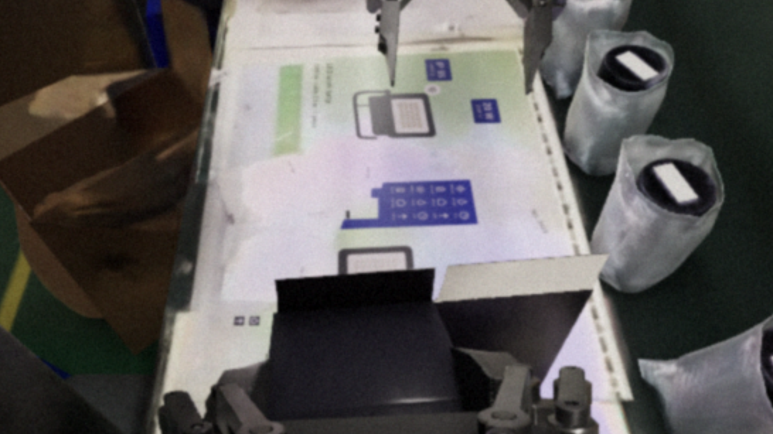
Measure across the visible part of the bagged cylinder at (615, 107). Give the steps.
Physical size ≈ 15.1 cm
Edges: (598, 174), (635, 31)
Apparent size = √((635 - 598)² + (174 - 31)²) = 148 px
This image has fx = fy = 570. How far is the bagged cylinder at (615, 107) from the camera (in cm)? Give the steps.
Depth = focal length · physical size / apparent size = 570 · 15.1 / 148 = 58.2 cm
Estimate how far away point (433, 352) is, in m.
0.23
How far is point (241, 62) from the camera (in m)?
0.77
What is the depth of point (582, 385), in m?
0.14
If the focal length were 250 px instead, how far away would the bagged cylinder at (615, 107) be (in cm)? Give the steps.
Depth = focal length · physical size / apparent size = 250 · 15.1 / 148 = 25.5 cm
